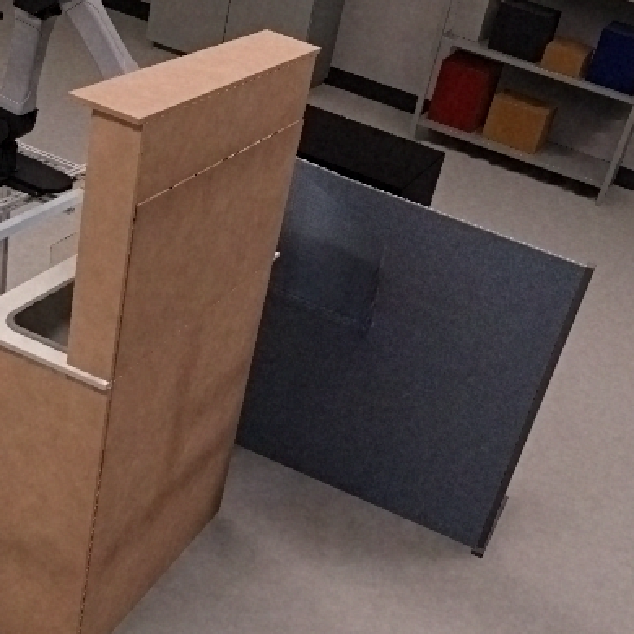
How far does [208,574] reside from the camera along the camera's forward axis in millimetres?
2238

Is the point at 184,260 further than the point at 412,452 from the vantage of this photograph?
No

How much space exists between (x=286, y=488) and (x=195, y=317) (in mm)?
860

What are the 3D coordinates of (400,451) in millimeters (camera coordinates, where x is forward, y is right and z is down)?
(2465, 204, 326)

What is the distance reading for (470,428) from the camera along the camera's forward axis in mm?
2355

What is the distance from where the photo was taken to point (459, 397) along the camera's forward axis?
2.331m

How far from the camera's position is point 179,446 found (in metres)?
2.004

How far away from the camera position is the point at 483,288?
218.8 centimetres

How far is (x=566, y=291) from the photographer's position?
83.26 inches

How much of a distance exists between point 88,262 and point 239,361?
67.8cm

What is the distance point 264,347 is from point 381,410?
32.5 centimetres

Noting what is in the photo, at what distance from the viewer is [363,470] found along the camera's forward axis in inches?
99.94

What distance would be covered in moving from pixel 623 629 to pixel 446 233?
1.043 metres

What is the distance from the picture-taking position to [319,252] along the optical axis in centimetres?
231.6

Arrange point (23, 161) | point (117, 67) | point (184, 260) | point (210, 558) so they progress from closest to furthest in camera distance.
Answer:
1. point (184, 260)
2. point (117, 67)
3. point (23, 161)
4. point (210, 558)

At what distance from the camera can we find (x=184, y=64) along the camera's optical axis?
1653 mm

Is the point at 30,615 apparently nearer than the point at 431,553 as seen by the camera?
Yes

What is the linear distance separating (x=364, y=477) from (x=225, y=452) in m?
0.419

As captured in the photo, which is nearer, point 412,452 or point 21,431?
point 21,431

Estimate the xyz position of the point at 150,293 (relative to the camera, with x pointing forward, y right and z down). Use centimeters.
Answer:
(161.7, -26.2, -3.6)

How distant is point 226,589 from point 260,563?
12.3cm

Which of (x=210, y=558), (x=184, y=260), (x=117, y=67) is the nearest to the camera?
(x=184, y=260)

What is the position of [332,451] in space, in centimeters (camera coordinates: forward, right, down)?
(255.1, 3.9, 33.7)
